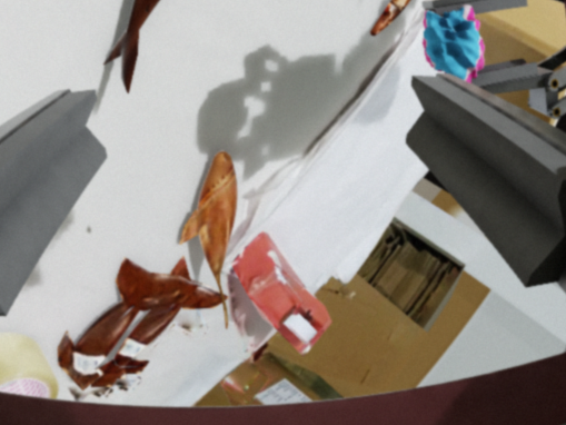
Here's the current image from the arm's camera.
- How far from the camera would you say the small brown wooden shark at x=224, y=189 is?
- about 39.3 centimeters
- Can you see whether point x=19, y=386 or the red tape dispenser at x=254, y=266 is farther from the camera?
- the red tape dispenser at x=254, y=266
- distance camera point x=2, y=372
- about 28.3 centimeters
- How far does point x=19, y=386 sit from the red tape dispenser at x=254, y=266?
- about 31.9 centimeters
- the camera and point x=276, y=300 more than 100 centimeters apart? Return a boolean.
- false
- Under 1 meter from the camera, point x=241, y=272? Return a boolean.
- true
